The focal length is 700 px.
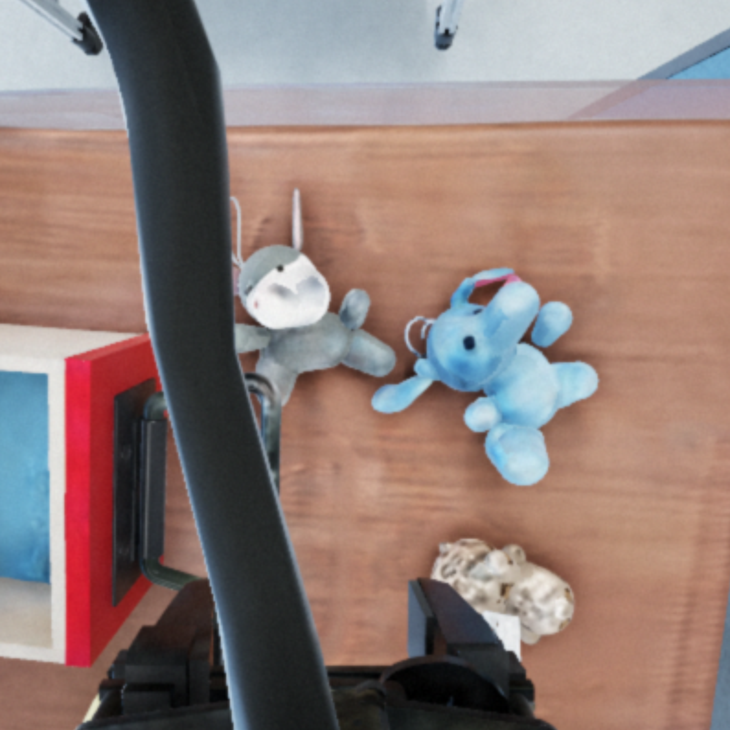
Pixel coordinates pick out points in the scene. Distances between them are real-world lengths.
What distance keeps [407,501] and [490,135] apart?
16.4 centimetres

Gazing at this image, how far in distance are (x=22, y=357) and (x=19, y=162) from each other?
0.121m

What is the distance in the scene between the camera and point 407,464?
321mm

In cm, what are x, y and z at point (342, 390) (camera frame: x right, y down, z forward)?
(-1.0, 1.2, 31.7)

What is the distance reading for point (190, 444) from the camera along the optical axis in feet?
0.146

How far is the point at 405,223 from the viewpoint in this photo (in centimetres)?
30.7

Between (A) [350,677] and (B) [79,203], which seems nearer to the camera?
(A) [350,677]

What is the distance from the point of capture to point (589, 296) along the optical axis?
309 mm

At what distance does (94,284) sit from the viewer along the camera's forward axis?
0.313 m

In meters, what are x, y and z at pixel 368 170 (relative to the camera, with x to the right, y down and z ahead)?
(0.001, -0.083, 0.304)

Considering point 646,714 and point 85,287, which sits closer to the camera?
point 85,287

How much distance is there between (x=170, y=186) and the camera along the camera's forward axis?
0.042 m

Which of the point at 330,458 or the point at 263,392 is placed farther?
the point at 330,458

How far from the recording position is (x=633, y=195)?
303 mm

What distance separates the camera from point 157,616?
33.5cm

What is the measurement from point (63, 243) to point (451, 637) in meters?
0.246

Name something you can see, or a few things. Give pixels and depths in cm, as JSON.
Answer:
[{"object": "blue elephant plush toy", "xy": [484, 352], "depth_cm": 27.7}, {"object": "drawer", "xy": [114, 420], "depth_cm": 25.3}]

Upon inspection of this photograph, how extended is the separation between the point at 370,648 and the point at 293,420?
0.390 feet
